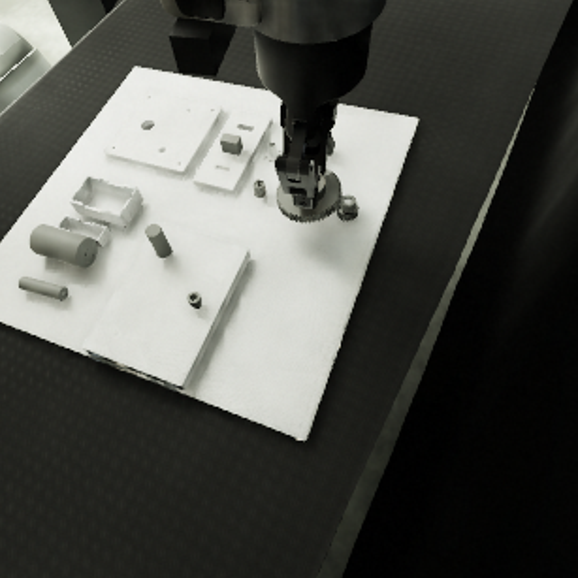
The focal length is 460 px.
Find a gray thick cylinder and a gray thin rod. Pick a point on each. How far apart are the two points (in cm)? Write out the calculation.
Gray thick cylinder: at (40, 243), depth: about 46.4 cm
Gray thin rod: at (44, 285), depth: about 45.7 cm
Difference in the image plane: about 4.2 cm
Depth difference = 46.4 - 45.7 = 0.7 cm
Total distance = sqrt(difference in the image plane^2 + depth difference^2) = sqrt(4.2^2 + 0.7^2) = 4.3 cm
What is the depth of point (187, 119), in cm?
55.7
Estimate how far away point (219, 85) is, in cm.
59.3
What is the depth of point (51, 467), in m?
0.393
